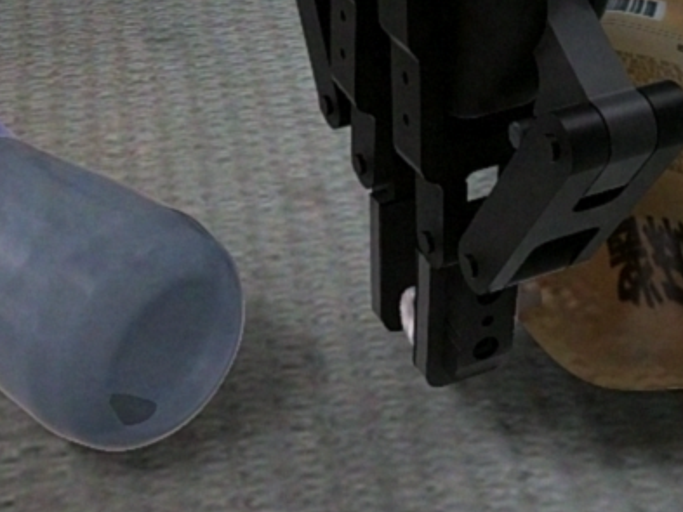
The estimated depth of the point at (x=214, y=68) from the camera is 48 centimetres.
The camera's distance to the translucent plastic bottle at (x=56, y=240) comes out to 30 centimetres.
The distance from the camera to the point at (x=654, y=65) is 39 centimetres.
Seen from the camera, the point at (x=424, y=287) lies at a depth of 30 centimetres.
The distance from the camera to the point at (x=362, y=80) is 29 centimetres.
